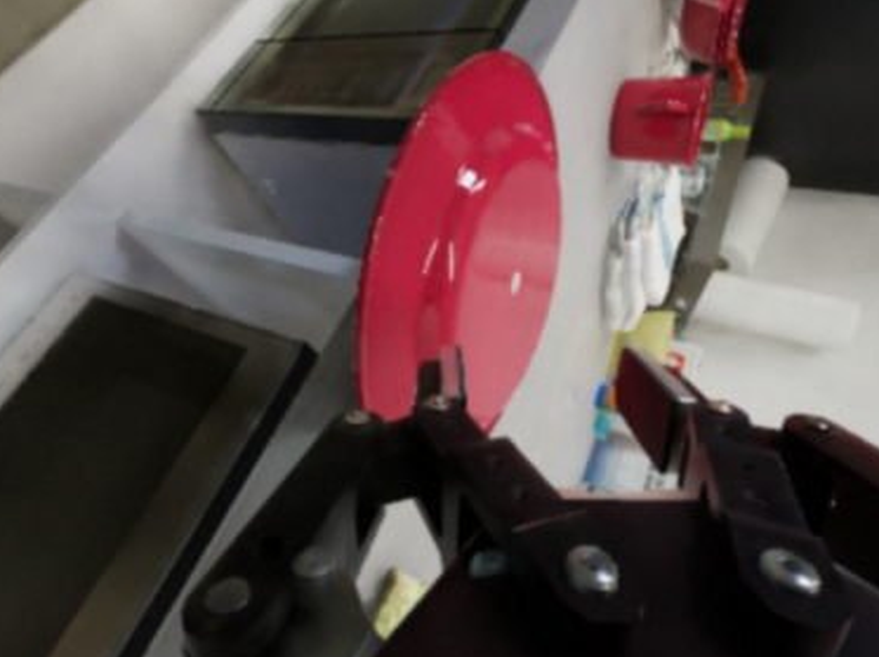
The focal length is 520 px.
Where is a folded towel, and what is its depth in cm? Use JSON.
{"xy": [625, 215], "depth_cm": 65.8}
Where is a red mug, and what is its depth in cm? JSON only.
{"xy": [656, 109], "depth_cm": 47.4}
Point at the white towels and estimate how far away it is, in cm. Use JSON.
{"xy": [656, 274], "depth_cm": 66.9}
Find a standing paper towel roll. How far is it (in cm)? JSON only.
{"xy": [729, 307], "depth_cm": 94.7}
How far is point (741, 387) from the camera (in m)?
0.977
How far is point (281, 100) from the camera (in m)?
0.504
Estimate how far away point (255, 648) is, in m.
0.068
